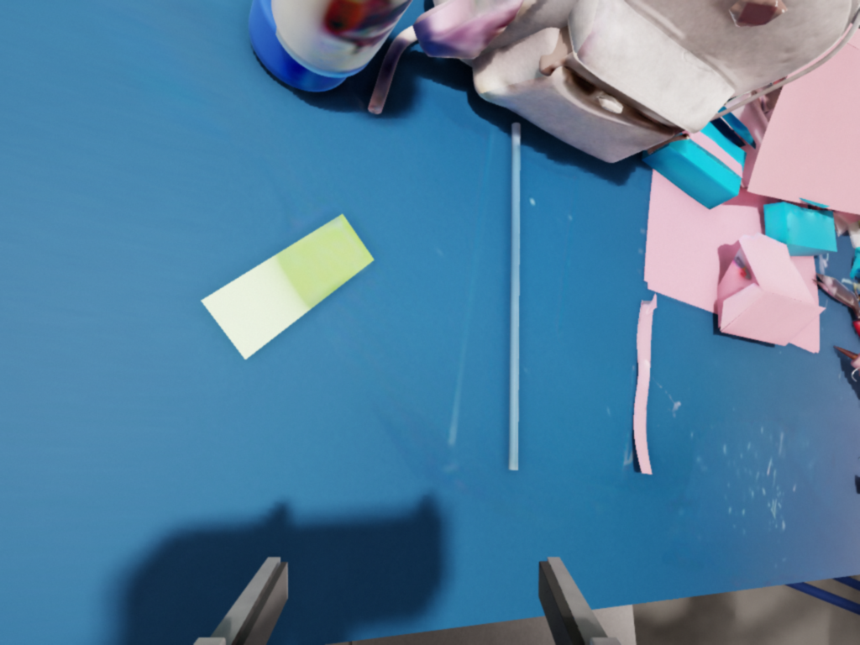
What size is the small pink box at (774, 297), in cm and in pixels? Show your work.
Physical size ≈ 10.6 cm
Endpoints: (724, 275), (817, 316)
Size in pixels = √((817 − 724)² + (316 − 275)²) = 102 px
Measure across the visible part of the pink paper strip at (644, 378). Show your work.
Physical size ≈ 15.5 cm
Endpoints: (641, 472), (647, 300)
Size in pixels = √((647 − 641)² + (472 − 300)²) = 172 px
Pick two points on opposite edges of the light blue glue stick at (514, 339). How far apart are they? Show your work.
Physical size ≈ 27.5 cm
Endpoints: (513, 470), (516, 122)
Size in pixels = √((516 − 513)² + (470 − 122)²) = 348 px
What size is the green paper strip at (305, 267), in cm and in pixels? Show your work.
Physical size ≈ 10.6 cm
Endpoints: (223, 330), (354, 231)
Size in pixels = √((354 − 223)² + (330 − 231)²) = 164 px
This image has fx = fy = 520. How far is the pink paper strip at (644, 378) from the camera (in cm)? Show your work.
Depth = focal length × physical size ÷ size in pixels = 520 × 15.5 ÷ 172 = 46.9 cm
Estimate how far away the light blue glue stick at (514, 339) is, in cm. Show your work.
Depth = focal length × physical size ÷ size in pixels = 520 × 27.5 ÷ 348 = 41.1 cm
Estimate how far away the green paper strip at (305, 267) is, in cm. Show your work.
Depth = focal length × physical size ÷ size in pixels = 520 × 10.6 ÷ 164 = 33.6 cm
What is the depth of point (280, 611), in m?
0.162
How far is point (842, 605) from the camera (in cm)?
149.4
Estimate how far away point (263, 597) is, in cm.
15.0
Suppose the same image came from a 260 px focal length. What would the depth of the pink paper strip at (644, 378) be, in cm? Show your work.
Depth = focal length × physical size ÷ size in pixels = 260 × 15.5 ÷ 172 = 23.4 cm
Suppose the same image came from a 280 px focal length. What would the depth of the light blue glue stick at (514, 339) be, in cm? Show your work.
Depth = focal length × physical size ÷ size in pixels = 280 × 27.5 ÷ 348 = 22.1 cm
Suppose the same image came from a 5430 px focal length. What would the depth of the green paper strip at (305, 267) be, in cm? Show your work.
Depth = focal length × physical size ÷ size in pixels = 5430 × 10.6 ÷ 164 = 351.0 cm
